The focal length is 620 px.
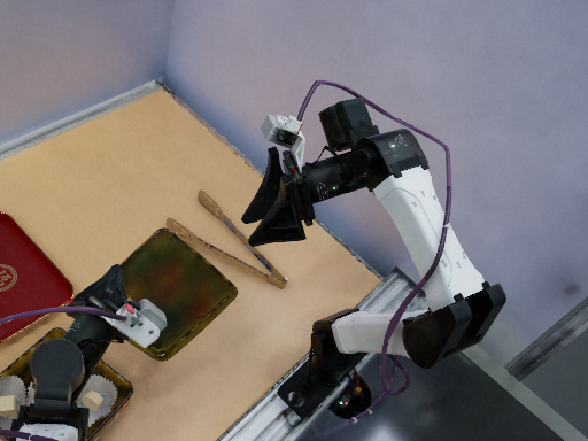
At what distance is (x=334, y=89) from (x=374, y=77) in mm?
102

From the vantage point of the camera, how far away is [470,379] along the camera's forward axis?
4.024 feet

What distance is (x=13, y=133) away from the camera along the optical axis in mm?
1295

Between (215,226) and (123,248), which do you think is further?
(215,226)

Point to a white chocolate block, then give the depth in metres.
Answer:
(94, 401), 0.975 metres

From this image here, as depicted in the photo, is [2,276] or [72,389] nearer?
[72,389]

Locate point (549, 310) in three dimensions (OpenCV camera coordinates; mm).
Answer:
(471, 166, 1144)

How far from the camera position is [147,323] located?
0.772m

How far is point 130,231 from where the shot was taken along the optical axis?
48.35 inches

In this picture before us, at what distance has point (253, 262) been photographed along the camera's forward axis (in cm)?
126.1

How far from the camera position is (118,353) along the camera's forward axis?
1.069 meters

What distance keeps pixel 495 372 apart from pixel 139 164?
2.819ft

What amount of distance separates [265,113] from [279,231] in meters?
0.561

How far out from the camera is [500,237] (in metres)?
1.135

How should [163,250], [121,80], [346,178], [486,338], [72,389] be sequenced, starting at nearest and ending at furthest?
[72,389]
[346,178]
[163,250]
[486,338]
[121,80]

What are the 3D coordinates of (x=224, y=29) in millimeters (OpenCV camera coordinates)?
(-150, -412, 1336)

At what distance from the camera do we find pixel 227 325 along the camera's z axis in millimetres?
1158

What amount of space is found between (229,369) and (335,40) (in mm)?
633
